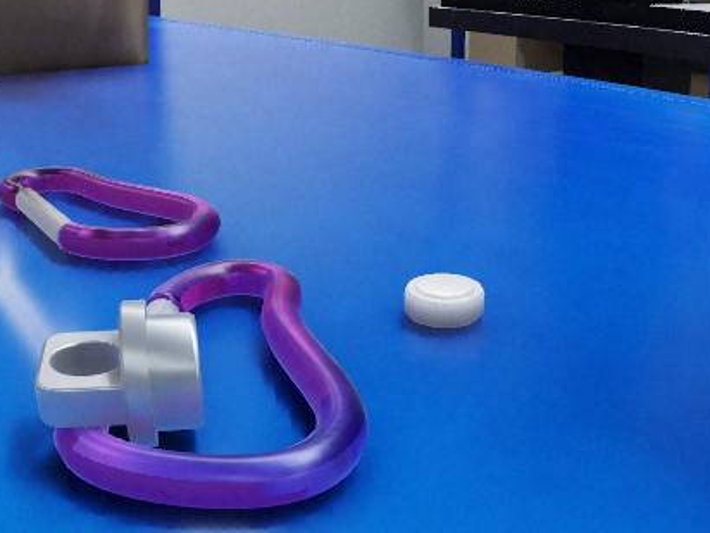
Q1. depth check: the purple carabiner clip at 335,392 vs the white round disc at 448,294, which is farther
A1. the white round disc

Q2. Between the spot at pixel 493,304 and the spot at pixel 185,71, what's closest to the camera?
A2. the spot at pixel 493,304

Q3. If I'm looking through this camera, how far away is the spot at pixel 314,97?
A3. 9.3 inches

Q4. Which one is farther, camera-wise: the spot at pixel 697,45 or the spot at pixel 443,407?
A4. the spot at pixel 697,45

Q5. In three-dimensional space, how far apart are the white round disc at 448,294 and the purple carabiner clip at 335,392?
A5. 1.0 inches

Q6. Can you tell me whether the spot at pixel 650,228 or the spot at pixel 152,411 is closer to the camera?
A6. the spot at pixel 152,411

